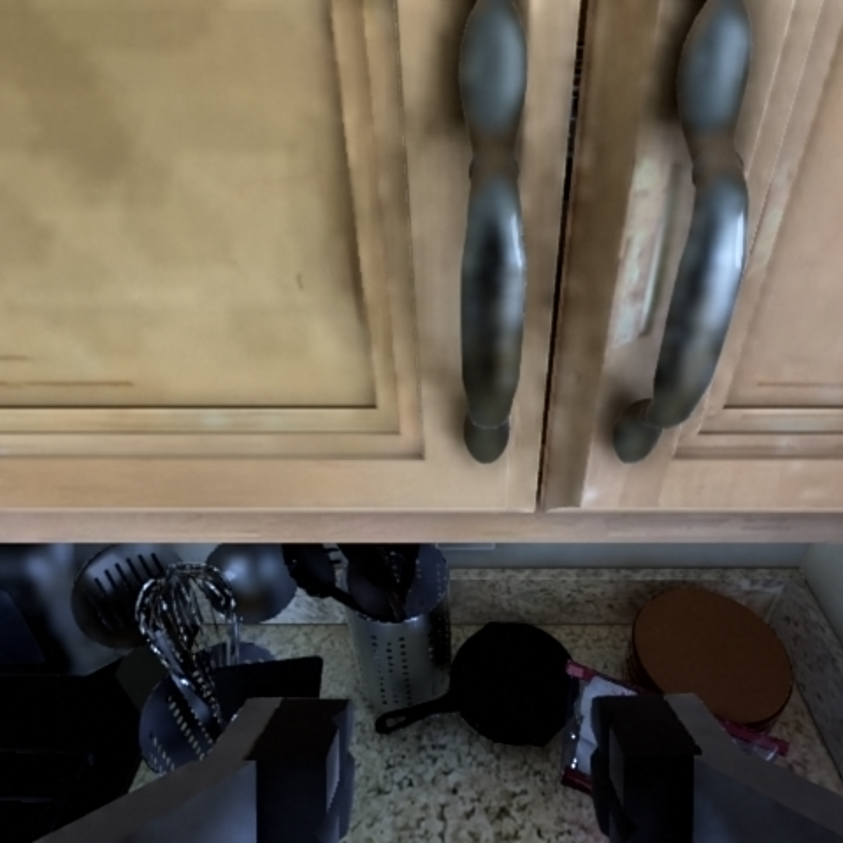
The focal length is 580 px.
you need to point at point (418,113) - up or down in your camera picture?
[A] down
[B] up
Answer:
[B]
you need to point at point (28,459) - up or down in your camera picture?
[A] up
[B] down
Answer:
[A]
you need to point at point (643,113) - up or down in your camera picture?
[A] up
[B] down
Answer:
[A]
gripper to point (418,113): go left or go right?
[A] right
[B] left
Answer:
[B]
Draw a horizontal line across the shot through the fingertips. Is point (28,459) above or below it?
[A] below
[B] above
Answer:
[B]
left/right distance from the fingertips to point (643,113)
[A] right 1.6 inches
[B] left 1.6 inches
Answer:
[A]
